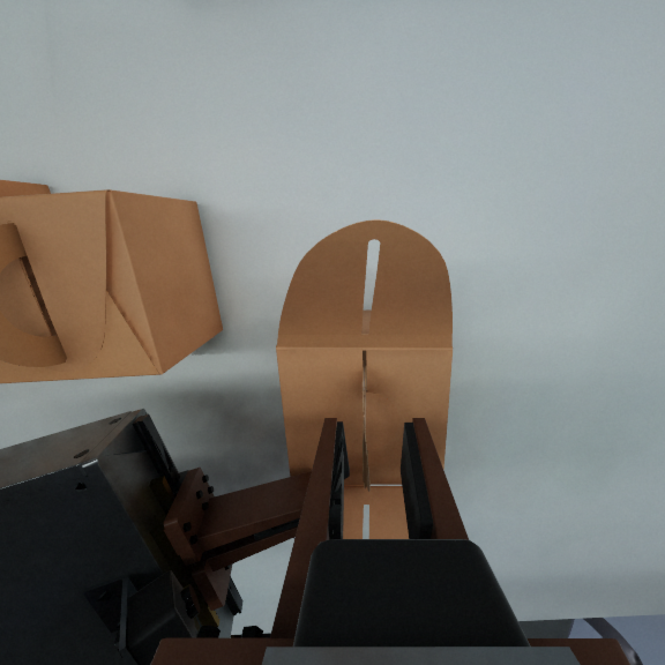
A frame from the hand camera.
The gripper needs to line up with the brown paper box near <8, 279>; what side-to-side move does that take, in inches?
left: 6.9 in
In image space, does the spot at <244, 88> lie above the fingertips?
yes
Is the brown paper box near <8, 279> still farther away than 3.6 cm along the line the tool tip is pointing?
yes
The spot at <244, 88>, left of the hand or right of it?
left
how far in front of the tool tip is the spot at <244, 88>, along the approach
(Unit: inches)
6.6 in
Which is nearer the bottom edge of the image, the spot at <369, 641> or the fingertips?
the spot at <369, 641>
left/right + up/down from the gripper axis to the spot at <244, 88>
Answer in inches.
left: 3.1 in / up: 5.2 in
